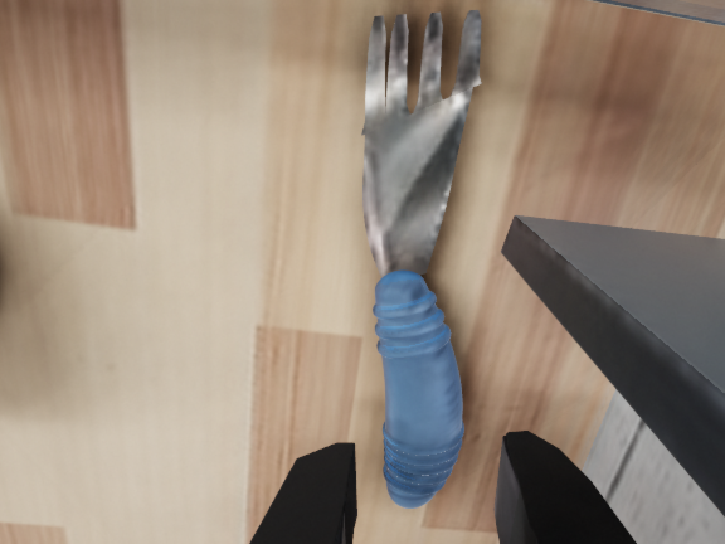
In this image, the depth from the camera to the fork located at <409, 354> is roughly 10cm.
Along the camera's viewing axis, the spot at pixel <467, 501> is 14cm out.
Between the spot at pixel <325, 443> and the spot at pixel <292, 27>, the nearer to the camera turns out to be the spot at pixel <292, 27>.
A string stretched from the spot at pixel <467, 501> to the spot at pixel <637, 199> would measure 11cm.
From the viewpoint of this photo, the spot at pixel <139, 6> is 9cm away.
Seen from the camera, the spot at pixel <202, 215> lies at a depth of 11cm.
